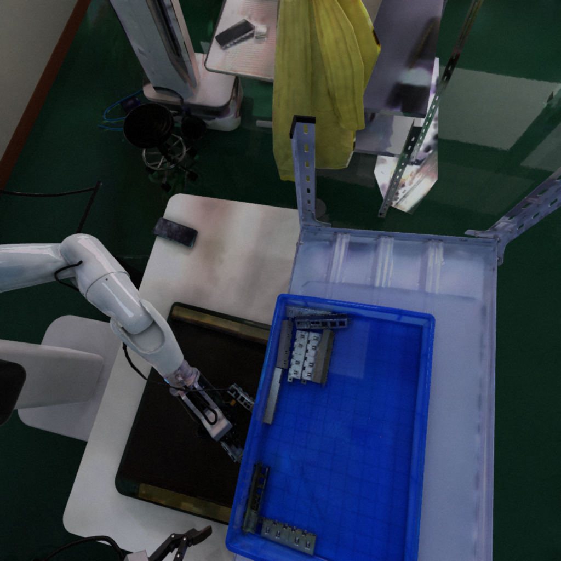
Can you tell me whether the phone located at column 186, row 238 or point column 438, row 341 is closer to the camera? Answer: Point column 438, row 341 sits closer.
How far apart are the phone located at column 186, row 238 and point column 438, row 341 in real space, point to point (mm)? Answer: Just about 943 mm.
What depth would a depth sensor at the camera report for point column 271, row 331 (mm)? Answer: Maybe 761 mm.
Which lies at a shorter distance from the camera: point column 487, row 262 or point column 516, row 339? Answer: The closer one is point column 487, row 262.
